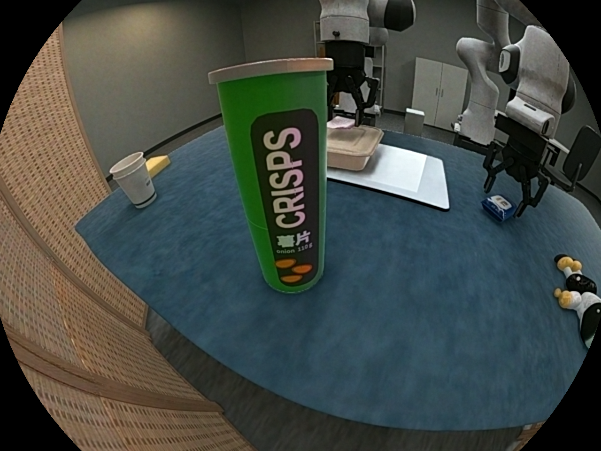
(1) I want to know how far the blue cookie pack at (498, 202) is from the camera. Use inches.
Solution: 10.6 inches
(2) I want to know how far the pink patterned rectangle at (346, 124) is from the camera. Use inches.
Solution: 15.7 inches
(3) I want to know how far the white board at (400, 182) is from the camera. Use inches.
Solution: 14.2 inches
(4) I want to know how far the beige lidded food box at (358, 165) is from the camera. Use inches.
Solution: 15.0 inches
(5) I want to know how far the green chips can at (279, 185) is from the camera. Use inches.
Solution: 5.2 inches
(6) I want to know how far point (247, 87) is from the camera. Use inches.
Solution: 3.6 inches
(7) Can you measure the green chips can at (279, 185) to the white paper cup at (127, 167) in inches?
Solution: 13.9 inches
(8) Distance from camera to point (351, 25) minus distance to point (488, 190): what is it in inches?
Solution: -2.9 inches
